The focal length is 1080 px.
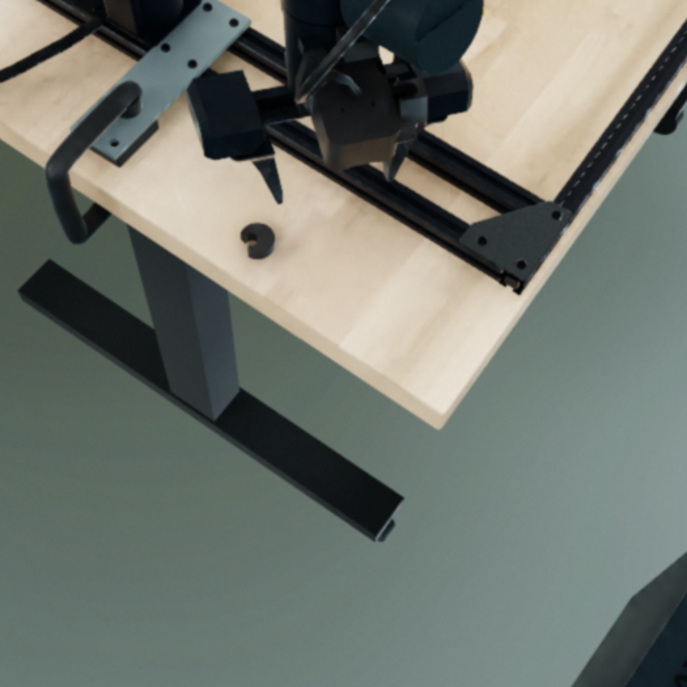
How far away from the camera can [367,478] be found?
60.85 inches

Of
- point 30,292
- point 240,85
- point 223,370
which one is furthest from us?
point 30,292

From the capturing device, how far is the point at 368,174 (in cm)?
84.6

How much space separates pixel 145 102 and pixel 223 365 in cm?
65.3

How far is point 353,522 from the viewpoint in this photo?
1524 millimetres

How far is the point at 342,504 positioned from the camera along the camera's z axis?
152.7 cm

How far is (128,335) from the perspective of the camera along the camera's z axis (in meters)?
1.632

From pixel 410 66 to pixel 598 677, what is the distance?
87.9 cm

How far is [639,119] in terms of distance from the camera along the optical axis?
0.876 metres

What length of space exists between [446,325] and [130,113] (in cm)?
29.4

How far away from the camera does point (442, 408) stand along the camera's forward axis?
0.777 metres

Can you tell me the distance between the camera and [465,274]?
2.715ft

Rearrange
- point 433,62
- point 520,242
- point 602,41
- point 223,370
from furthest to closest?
1. point 223,370
2. point 602,41
3. point 520,242
4. point 433,62

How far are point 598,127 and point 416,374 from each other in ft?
0.920

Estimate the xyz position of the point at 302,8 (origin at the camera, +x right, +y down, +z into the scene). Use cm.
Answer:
(-2.4, -20.2, 65.7)

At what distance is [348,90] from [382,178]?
0.172m

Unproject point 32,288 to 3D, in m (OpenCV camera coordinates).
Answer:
(-0.471, -0.083, 1.661)

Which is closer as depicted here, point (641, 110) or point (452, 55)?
point (452, 55)

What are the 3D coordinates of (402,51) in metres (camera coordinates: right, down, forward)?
(0.033, -0.165, 0.610)

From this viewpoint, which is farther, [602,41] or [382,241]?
[602,41]

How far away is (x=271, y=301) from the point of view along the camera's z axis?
81.2cm

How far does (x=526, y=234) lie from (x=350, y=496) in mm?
786

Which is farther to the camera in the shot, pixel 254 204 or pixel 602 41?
pixel 602 41
